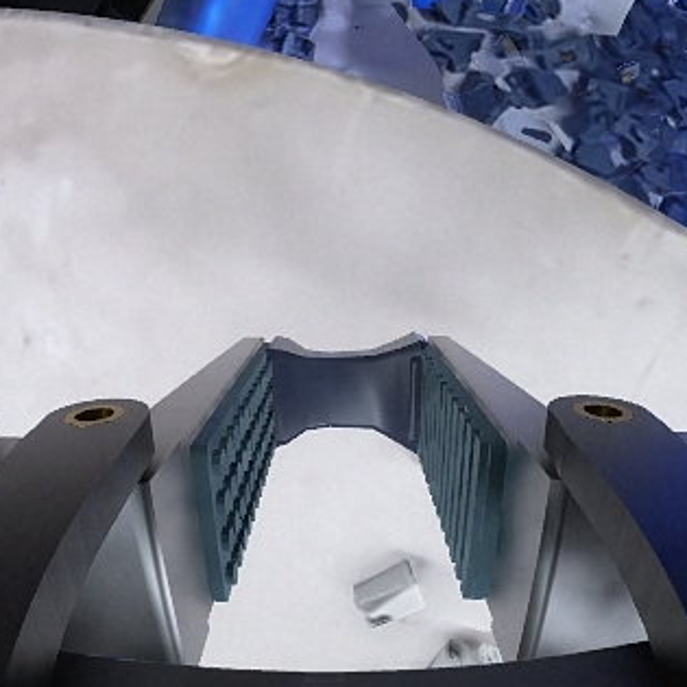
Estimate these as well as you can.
<question>camera to the small grey block at 384,603 distance pls
No need to be exact. Don't use digits.</question>
<answer>sixteen centimetres</answer>
<question>Which is closest to the camera between the point at 393,417 and the point at 520,653?</question>
<answer>the point at 520,653</answer>
<question>How much distance separates the camera from the point at 607,20? No need to be exact. Don't use digits.</question>
<answer>thirty-one centimetres</answer>
<question>Answer this for the image: the point at 341,20 closer to the camera than the point at 369,365? Write 1 for yes and 0 for no.</question>
<answer>0</answer>
<question>What distance separates the point at 406,568 from the camera? No need to be exact. Don't use digits.</question>
<answer>seventeen centimetres</answer>
<question>how far between the small grey block at 384,603 and the point at 607,20
No need to be exact. Don't use digits.</question>
<answer>thirty-nine centimetres</answer>
<question>Tell me the distance between the camera and the point at 583,94. No need to be exact. Don't use digits.</question>
<answer>thirty-three centimetres</answer>
<question>How far off is the point at 583,94 from the point at 406,568? No need to be exact. Don't use digits.</question>
<answer>thirty-three centimetres</answer>
